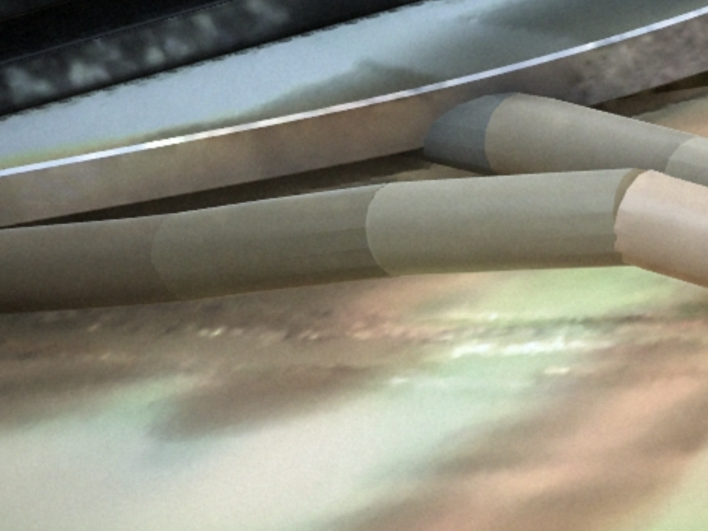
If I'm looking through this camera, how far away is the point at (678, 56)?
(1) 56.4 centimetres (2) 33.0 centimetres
1
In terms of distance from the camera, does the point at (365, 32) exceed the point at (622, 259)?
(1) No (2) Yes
2
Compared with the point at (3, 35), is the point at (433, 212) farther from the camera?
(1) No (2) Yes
1
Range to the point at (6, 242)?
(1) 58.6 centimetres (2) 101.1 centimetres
1
